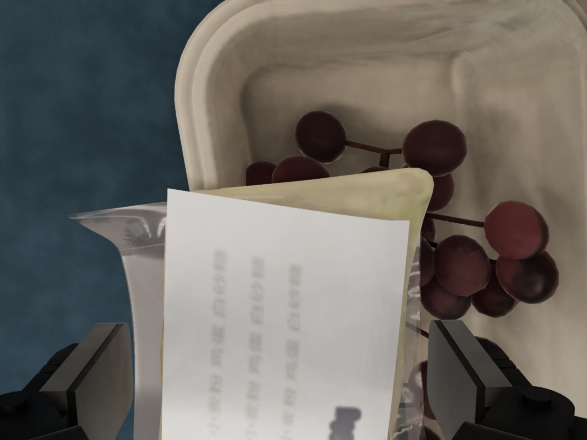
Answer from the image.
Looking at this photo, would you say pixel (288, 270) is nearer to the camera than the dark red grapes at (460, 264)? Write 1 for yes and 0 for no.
1
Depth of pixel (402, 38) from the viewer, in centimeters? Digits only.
20.2
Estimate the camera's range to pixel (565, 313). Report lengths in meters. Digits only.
0.206
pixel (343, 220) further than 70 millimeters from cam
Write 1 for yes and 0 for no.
1
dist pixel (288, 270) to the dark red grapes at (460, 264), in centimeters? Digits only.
6.8
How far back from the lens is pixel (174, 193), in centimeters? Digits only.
13.9
